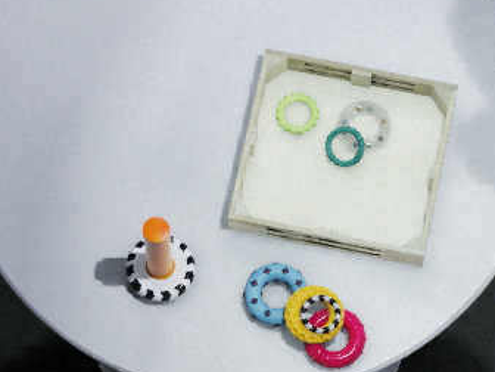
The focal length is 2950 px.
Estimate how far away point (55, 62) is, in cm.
455.6
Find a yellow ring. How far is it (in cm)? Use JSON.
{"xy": [308, 291], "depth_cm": 437.2}
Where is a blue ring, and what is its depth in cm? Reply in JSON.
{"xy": [271, 316], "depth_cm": 438.4}
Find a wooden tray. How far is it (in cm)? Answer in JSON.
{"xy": [371, 201], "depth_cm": 446.5}
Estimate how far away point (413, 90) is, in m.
4.51
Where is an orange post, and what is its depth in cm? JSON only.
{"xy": [159, 257], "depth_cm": 432.0}
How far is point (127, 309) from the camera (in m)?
4.42
